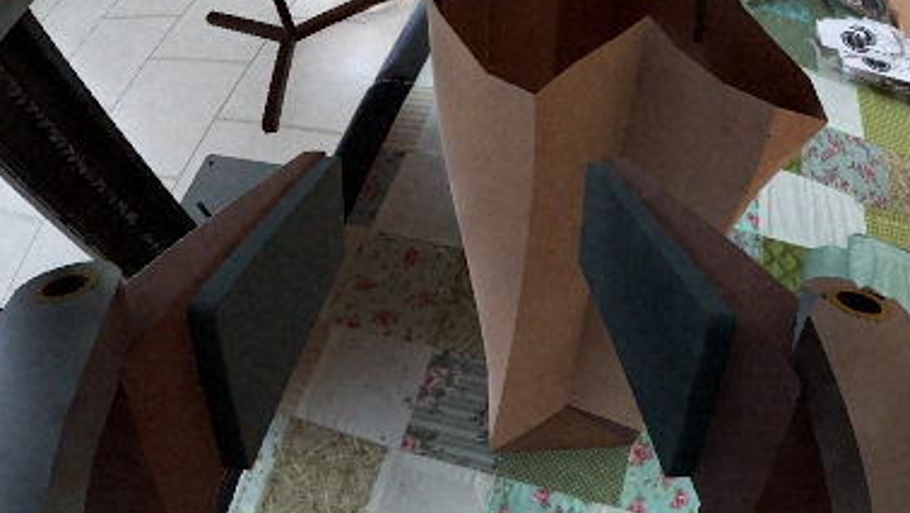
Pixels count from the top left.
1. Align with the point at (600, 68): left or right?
right
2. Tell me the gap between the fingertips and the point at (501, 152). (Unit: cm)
5.7
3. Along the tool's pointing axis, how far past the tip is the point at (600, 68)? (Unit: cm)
5.8
